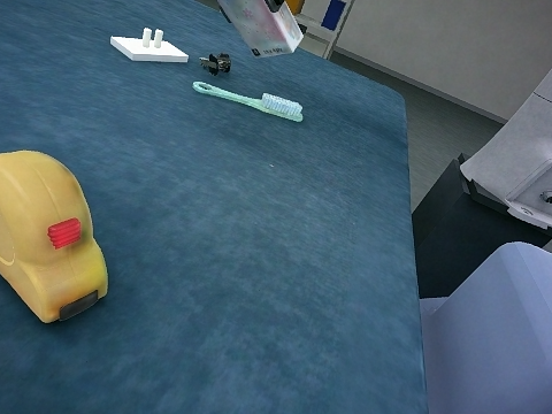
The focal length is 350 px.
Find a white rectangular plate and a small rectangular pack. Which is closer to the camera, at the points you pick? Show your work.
White rectangular plate: at (129, 46), depth ≈ 50.3 cm
Small rectangular pack: at (248, 21), depth ≈ 32.6 cm
Depths: 32.6 < 50.3
Closer: small rectangular pack
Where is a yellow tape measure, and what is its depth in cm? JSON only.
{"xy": [59, 242], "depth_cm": 16.0}
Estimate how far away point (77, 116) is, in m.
0.334
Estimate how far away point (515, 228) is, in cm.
52.1
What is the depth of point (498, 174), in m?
0.514
